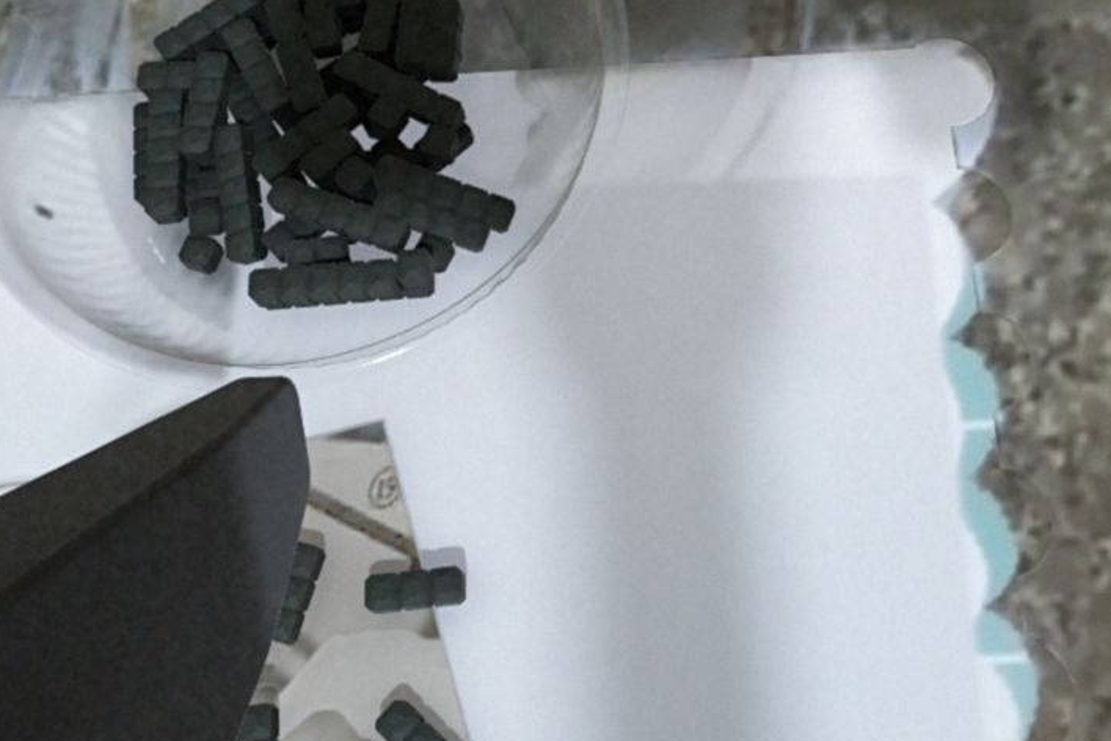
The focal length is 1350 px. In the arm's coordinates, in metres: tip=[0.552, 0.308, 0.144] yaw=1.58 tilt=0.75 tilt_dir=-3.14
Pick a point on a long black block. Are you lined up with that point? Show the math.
Long black block: pixel (287, 54)
Going straight down, the gripper lands at: (770, 644)
Gap right in the picture ≈ -0.125 m
Gap up in the picture ≈ 0.159 m
Picture right, in the arm's axes = (cos(yaw), sin(yaw)) = (cos(1.58), sin(1.58)) = (-0.009, 1.000)
Picture up, in the arm's axes = (-sin(yaw), cos(yaw)) = (-1.000, -0.009)
Move = gap right × picture right + gap up × picture up = -0.125 × (-0.009, 1.000) + 0.159 × (-1.000, -0.009) = (-0.158, -0.126) m
Goal = tip + move = (0.552, 0.308) + (-0.158, -0.126) = (0.394, 0.182) m
Distance to move = √((-0.158)² + (-0.126)²) = 0.202 m
Lined up (within 0.02 m)? 0.202 ≥ 0.02, so no
